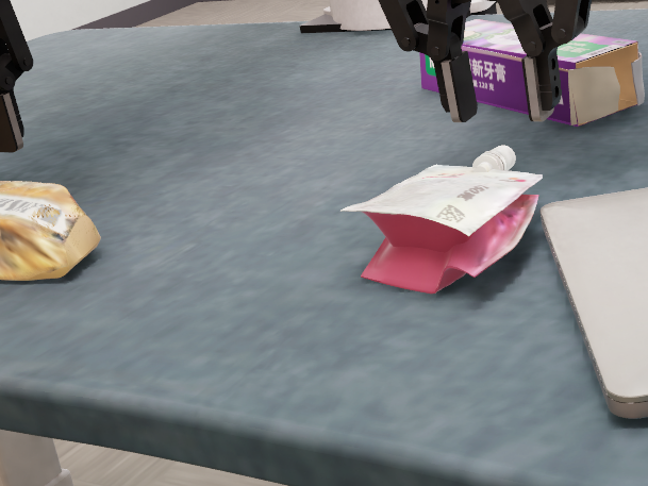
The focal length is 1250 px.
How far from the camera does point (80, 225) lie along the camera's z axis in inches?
28.89

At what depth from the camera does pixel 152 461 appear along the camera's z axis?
2.033m

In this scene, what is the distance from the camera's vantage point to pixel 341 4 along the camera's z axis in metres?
1.227

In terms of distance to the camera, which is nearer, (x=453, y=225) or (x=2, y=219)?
(x=453, y=225)

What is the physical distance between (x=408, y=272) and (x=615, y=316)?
0.132 m

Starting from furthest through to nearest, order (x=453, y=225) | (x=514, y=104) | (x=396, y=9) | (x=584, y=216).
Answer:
1. (x=514, y=104)
2. (x=396, y=9)
3. (x=584, y=216)
4. (x=453, y=225)

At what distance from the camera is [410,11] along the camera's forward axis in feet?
2.371

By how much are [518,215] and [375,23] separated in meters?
0.600

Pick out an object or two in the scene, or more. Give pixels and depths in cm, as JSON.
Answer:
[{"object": "gray closed laptop", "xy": [626, 261], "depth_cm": 56.5}]

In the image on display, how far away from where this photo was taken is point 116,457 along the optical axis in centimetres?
206.5

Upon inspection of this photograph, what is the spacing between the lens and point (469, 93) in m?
0.721

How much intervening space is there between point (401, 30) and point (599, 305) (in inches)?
9.58

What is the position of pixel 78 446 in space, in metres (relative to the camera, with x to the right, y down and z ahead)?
(-0.408, 0.337, 2.127)

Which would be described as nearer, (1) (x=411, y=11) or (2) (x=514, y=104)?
(1) (x=411, y=11)

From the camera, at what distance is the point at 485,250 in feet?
1.961

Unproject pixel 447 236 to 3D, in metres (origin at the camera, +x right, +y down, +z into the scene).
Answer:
(0.059, -0.003, 0.600)

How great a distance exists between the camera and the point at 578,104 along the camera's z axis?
31.69 inches

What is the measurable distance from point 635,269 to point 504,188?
0.353 ft
